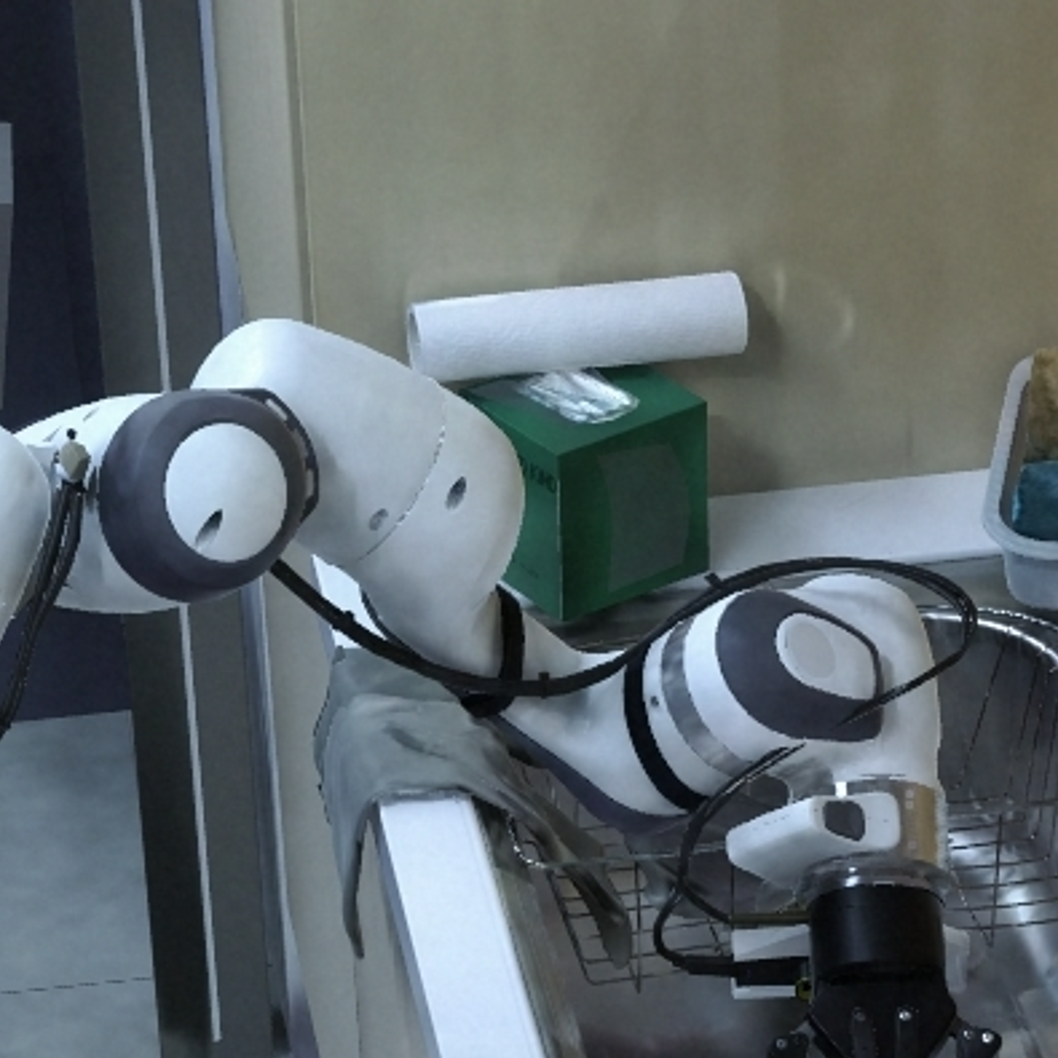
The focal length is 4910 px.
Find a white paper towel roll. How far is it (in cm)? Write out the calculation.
Position in the image: (545, 344)
Opposite edges: (407, 344), (746, 311)
Size in the image = √((746 − 407)² + (344 − 311)²) = 341 px
True size ≈ 22.1 cm
Distance from the camera = focal length × true size ÷ size in the image = 4910 × 22.1 ÷ 341 = 318.2 cm
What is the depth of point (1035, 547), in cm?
309.5
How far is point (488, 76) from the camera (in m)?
3.13
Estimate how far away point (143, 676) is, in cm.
410.0
